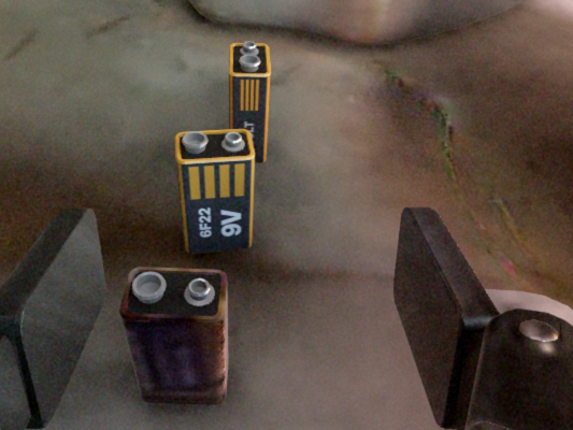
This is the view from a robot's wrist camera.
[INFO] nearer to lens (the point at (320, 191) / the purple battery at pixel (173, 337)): The purple battery at pixel (173, 337).
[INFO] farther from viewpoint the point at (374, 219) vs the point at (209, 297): The point at (374, 219).
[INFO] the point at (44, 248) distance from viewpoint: 91 mm.
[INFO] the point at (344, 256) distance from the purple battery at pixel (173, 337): 91 mm.
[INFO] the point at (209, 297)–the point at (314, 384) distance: 55 mm.
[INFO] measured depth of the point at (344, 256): 214 mm.
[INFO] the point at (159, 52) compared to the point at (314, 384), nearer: The point at (314, 384).
